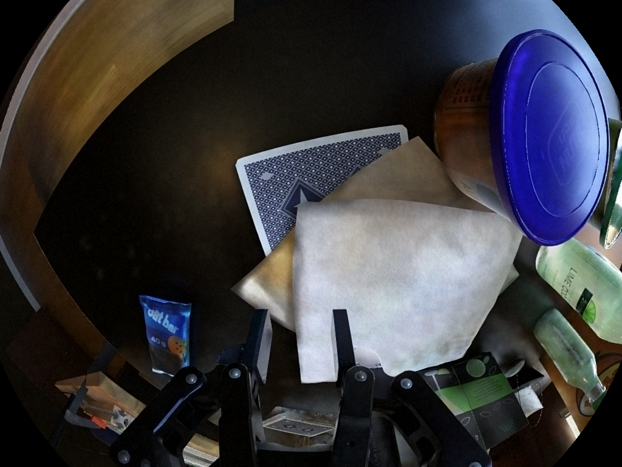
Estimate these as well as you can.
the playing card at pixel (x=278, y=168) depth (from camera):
11.0 centimetres
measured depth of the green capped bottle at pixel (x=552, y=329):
15.4 centimetres
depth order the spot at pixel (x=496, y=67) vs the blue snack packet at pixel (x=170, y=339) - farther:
The blue snack packet at pixel (x=170, y=339)
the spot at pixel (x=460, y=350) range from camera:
17.7 centimetres
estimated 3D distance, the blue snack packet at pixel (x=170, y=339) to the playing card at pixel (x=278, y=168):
15.7 centimetres
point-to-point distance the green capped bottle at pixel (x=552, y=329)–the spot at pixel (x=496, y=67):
31.5 centimetres
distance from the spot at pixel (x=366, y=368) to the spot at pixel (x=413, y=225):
7.7 centimetres
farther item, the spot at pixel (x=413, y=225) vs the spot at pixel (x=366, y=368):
The spot at pixel (x=413, y=225)
